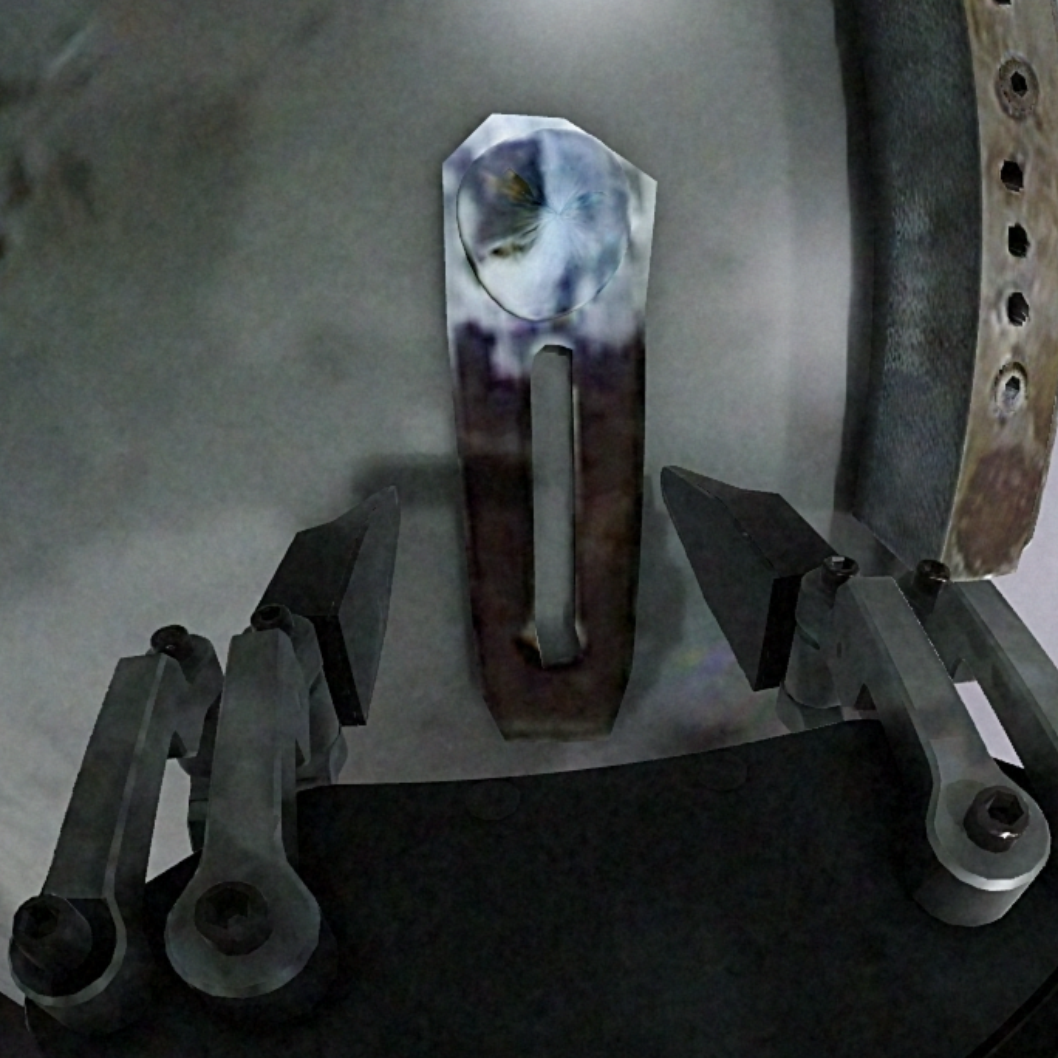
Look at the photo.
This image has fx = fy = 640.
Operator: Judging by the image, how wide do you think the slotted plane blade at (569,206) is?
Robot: Close to 1.7 in.
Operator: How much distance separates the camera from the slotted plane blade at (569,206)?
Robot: Somewhere near 4.6 in.
